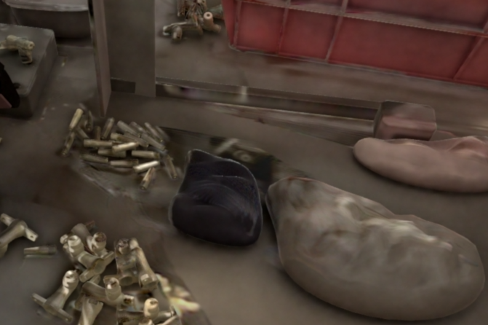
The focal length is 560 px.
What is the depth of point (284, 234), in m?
0.463
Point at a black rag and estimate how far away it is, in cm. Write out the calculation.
Location: (234, 214)
Edges: (179, 188), (262, 214)
Size in pixels = sqrt((262 - 179)^2 + (214 - 188)^2) = 87 px
Physical size: about 7.5 cm
Distance from the camera = focal length * physical size / size in pixels = 560 * 7.5 / 87 = 48.3 cm
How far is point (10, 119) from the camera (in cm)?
55.5
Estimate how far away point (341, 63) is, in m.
0.623
